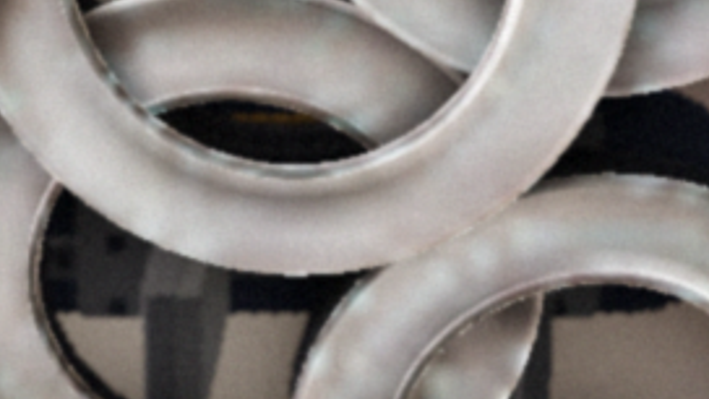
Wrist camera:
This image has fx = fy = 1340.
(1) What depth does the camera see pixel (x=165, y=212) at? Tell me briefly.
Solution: The camera sees pixel (x=165, y=212) at a depth of 5.4 inches.
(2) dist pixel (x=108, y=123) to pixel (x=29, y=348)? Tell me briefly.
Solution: The estimated distance from pixel (x=29, y=348) to pixel (x=108, y=123) is 1.2 inches.
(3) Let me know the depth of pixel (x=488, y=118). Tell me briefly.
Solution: The depth at pixel (x=488, y=118) is 5.2 inches.
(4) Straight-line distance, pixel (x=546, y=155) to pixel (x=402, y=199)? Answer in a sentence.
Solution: Measured in 3D, the distance from pixel (x=546, y=155) to pixel (x=402, y=199) is 0.6 inches.
